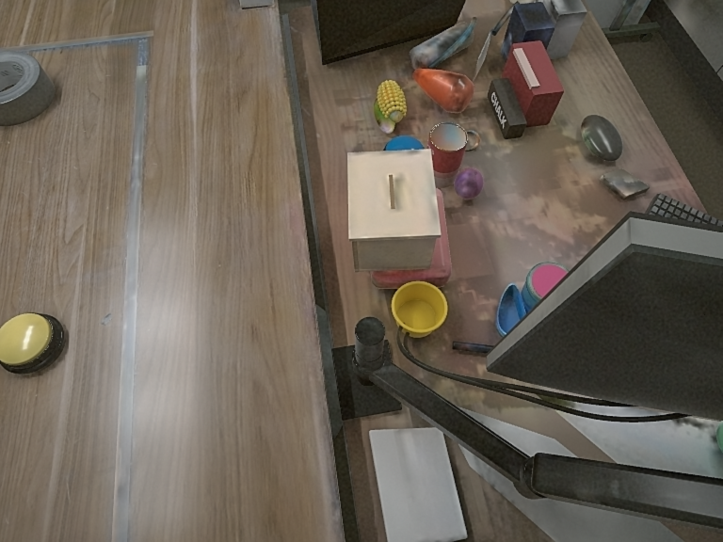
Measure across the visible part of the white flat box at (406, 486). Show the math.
True span ~ 10.3 cm
Edge pixels: (378, 491), (453, 478)
Span in the image = sqrt((453 - 378)**2 + (491 - 478)**2) = 76 px
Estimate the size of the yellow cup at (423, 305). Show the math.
True span ~ 8.6 cm
Edge pixels: (395, 319), (444, 295)
Span in the image = sqrt((444 - 395)**2 + (319 - 295)**2) = 55 px
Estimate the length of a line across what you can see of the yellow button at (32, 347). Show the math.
True span ~ 8.3 cm
Edge pixels: (32, 312), (32, 373)
Span in the image = 373 - 312 = 61 px
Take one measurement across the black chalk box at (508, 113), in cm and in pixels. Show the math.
True span ~ 13.2 cm
Edge pixels: (494, 79), (518, 137)
Span in the image = sqrt((518 - 494)**2 + (137 - 79)**2) = 63 px
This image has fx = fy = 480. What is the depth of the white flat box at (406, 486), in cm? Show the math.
Distance = focal length * true span / span in the image = 480 * 10.3 / 76 = 65.1 cm
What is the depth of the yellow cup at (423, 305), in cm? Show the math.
Distance = focal length * true span / span in the image = 480 * 8.6 / 55 = 75.1 cm
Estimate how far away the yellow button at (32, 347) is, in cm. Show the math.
Distance = focal length * true span / span in the image = 480 * 8.3 / 61 = 65.3 cm
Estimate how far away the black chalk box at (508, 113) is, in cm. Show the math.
Distance = focal length * true span / span in the image = 480 * 13.2 / 63 = 100.6 cm
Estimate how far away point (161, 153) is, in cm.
83.1
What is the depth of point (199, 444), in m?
0.612
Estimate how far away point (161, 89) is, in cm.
90.3
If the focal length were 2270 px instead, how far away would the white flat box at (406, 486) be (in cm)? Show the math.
Distance = focal length * true span / span in the image = 2270 * 10.3 / 76 = 307.6 cm
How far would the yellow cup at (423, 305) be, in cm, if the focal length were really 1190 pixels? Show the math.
Distance = focal length * true span / span in the image = 1190 * 8.6 / 55 = 186.1 cm
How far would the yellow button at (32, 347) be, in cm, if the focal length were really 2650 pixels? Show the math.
Distance = focal length * true span / span in the image = 2650 * 8.3 / 61 = 360.6 cm
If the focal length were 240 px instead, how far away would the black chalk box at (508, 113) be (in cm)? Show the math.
Distance = focal length * true span / span in the image = 240 * 13.2 / 63 = 50.3 cm
